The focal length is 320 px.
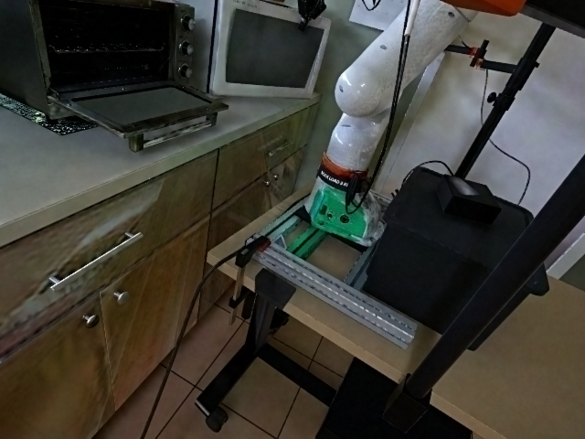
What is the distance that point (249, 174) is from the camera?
1.150 m

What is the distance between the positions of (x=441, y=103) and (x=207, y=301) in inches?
49.98

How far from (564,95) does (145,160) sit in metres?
1.428

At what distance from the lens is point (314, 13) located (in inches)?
41.83

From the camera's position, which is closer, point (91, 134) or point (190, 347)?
point (91, 134)

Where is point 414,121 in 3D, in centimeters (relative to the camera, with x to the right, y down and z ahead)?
(53.6, -43.2, 141.4)

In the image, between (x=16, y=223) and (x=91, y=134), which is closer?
(x=16, y=223)

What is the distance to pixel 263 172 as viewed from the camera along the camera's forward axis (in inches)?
49.89

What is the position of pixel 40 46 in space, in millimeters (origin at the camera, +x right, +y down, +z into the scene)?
(-453, -312, 579)

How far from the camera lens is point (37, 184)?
523 millimetres

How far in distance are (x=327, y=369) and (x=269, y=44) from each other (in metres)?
1.303

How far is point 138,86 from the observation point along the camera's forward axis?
0.799 metres

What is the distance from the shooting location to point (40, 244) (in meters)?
0.508

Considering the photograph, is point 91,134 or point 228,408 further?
point 228,408

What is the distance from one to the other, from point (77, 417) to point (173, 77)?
3.036 feet

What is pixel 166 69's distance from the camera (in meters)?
0.882

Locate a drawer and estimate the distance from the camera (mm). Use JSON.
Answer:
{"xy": [243, 156], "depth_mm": 1041}

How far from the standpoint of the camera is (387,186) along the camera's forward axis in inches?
62.84
